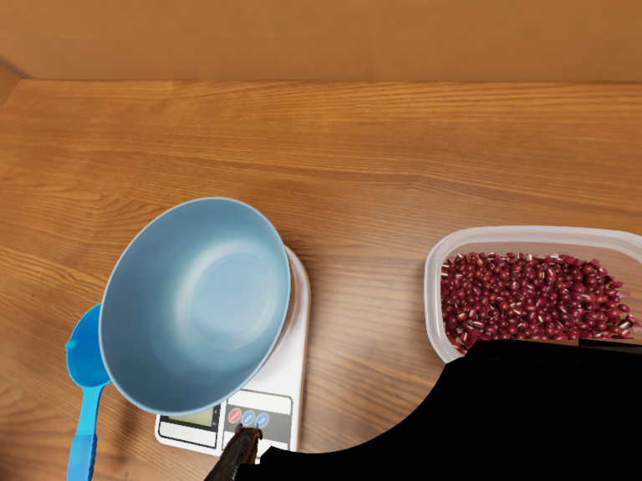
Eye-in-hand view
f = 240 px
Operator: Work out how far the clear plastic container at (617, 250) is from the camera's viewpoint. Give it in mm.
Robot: 175
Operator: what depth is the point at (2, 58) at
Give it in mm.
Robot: 540
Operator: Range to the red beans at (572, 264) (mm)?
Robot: 196
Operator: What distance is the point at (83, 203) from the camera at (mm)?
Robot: 401
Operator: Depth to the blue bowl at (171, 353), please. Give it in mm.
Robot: 225
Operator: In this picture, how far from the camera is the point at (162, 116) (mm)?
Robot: 432
